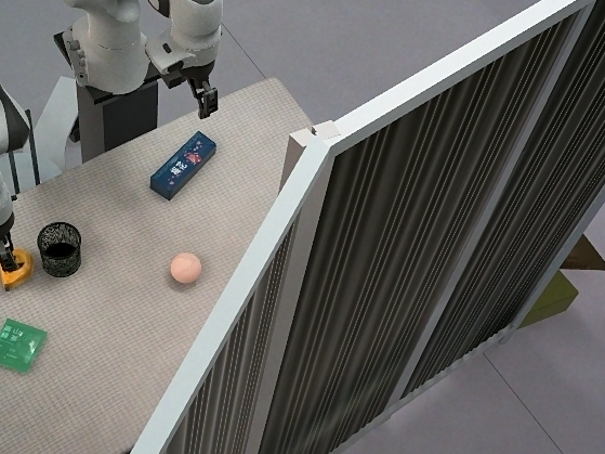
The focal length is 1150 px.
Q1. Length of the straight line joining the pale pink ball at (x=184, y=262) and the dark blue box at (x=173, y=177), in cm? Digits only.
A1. 22

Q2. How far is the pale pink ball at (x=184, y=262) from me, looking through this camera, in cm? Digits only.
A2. 232

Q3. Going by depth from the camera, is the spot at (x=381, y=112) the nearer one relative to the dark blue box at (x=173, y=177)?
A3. Yep.

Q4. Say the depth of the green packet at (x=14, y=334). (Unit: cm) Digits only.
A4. 225

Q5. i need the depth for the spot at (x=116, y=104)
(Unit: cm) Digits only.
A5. 258

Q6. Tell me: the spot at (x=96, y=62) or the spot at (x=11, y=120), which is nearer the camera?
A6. spot at (x=11, y=120)

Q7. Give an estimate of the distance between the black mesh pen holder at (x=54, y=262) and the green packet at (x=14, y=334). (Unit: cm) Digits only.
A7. 16

